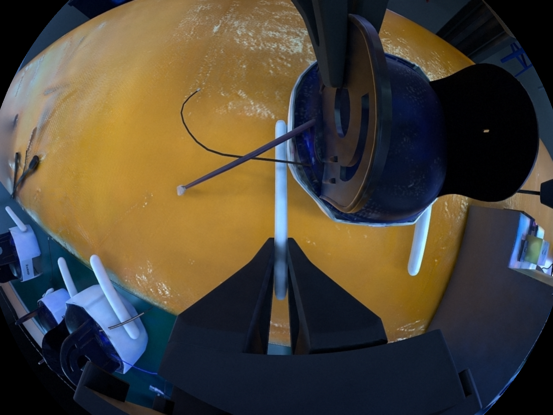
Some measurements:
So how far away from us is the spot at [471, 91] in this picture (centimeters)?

~5.6 centimeters

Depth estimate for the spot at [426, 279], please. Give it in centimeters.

~18.1 centimeters

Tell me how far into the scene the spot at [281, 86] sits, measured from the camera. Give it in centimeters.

~17.0 centimeters

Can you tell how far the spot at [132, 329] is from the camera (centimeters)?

~17.6 centimeters

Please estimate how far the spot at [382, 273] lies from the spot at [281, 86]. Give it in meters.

~0.214 meters

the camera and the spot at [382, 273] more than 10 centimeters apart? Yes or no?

yes

